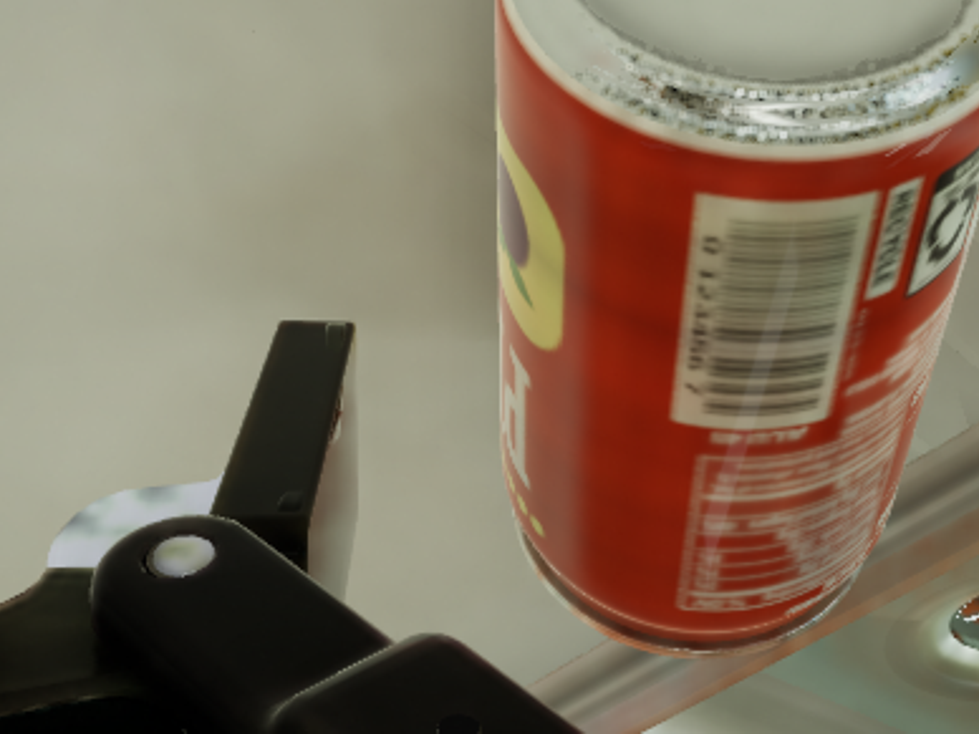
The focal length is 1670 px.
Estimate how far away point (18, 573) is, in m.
0.319
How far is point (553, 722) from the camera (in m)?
0.090
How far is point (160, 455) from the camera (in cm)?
29.0
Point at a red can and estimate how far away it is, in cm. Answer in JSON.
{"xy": [861, 13], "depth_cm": 17.7}
